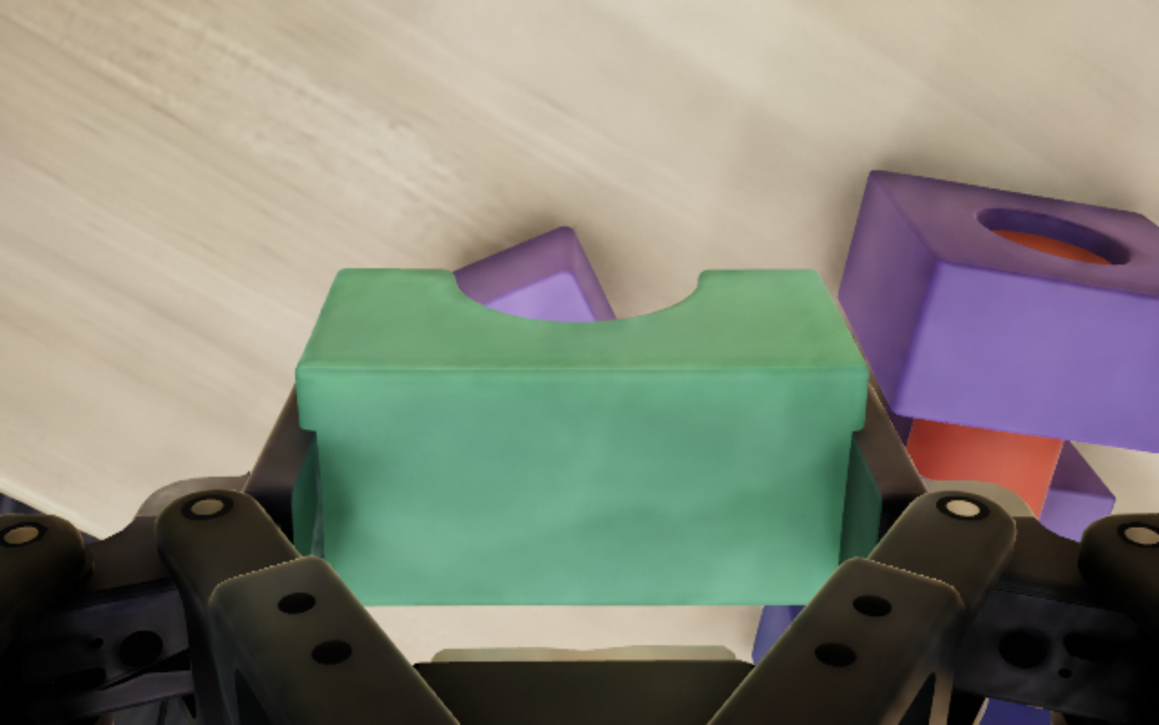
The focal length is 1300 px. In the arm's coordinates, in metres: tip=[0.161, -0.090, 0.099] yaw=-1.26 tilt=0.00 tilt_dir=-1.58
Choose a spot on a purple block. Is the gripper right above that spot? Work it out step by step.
Purple block: at (922, 316)
Where the gripper would land: (578, 163)
Error right in the picture ≈ 0.074 m
Error up in the picture ≈ -0.013 m
Picture right, in the arm's axes = (cos(yaw), sin(yaw)) = (cos(-1.26), sin(-1.26)) = (0.306, -0.952)
Picture up, in the arm's axes = (-sin(yaw), cos(yaw)) = (0.952, 0.306)
Move = error right × picture right + error up × picture up = 0.074 × (0.306, -0.952) + (-0.013) × (0.952, 0.306) = (0.010, -0.074) m
Goal = tip + move = (0.161, -0.090) + (0.010, -0.074) = (0.171, -0.164) m
Distance to move = √(0.010² + (-0.074)²) = 0.075 m
Lined up (within 0.02 m)? 0.075 ≥ 0.02, so no
